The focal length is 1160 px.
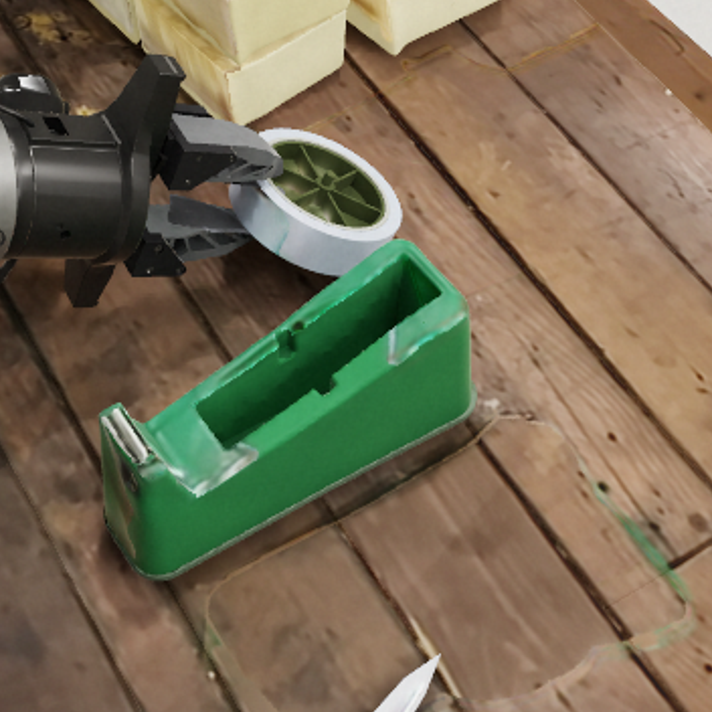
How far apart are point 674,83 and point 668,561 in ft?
2.706

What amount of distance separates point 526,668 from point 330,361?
0.614ft

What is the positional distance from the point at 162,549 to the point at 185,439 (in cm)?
5.4

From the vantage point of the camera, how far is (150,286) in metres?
0.689

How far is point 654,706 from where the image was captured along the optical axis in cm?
55.3

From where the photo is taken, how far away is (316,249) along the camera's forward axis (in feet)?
2.088

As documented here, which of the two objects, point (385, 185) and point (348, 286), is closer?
point (348, 286)

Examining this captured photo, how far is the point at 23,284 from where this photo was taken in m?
0.685

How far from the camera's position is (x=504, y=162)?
769mm

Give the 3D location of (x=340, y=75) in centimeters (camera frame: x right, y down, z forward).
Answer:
(-1.0, -19.2, 80.9)

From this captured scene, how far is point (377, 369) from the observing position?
553 mm

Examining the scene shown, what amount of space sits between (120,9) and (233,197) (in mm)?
225

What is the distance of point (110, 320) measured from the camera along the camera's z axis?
2.207 ft

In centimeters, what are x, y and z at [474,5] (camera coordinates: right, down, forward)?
(8.6, -25.2, 84.9)

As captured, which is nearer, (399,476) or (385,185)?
(399,476)

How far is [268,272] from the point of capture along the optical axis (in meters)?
0.701

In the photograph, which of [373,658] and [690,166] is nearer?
[373,658]
